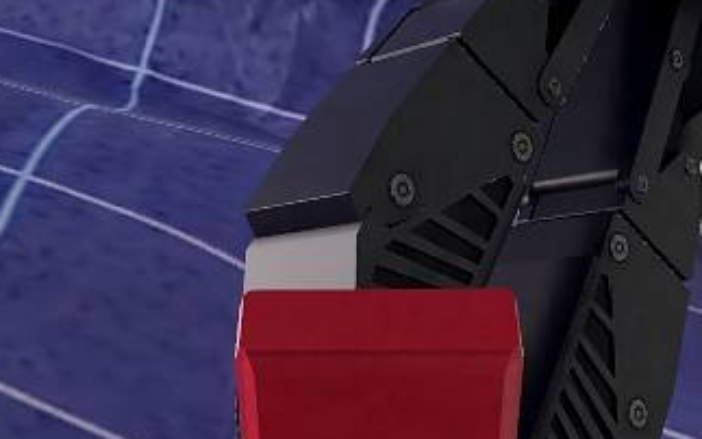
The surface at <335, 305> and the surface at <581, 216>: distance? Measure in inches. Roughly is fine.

It's about 4 inches.

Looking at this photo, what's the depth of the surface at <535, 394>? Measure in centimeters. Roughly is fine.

Roughly 22 centimeters.

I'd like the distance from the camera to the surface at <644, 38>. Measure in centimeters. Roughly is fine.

The camera is 26 centimeters from the surface at <644, 38>.

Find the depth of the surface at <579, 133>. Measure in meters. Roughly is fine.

That's 0.25 meters.

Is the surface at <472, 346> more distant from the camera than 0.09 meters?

yep

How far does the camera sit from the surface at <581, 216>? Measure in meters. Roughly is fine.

The camera is 0.24 meters from the surface at <581, 216>.

